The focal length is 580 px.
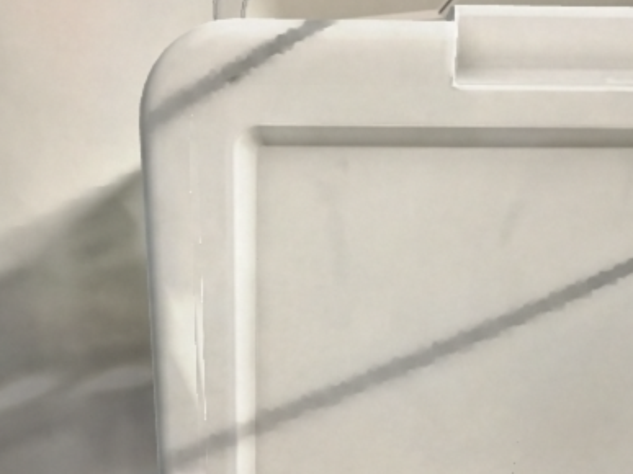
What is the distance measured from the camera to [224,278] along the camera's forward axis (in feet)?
0.465

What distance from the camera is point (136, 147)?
10.04 inches

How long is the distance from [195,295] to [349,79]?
6.3 centimetres

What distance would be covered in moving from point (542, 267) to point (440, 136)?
4.5 centimetres

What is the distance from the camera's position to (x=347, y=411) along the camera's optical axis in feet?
0.524

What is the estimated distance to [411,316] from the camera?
155 mm

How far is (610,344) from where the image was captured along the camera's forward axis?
162 mm

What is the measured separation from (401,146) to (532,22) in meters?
0.042

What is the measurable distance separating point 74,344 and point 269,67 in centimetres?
19.4

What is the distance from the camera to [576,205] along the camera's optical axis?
6.01 inches

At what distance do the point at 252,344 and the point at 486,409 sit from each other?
0.068 metres

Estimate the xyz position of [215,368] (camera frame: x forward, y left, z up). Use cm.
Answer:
(14.7, 2.7, -3.5)

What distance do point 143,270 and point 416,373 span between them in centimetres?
15.3

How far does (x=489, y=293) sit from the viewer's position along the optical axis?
0.155 metres

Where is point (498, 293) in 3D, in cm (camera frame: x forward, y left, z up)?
(15.6, -4.7, -1.5)

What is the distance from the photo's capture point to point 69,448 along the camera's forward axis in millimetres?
277

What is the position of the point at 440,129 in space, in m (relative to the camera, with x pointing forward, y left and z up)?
(0.141, -0.028, 0.024)

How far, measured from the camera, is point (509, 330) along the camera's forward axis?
0.158 meters
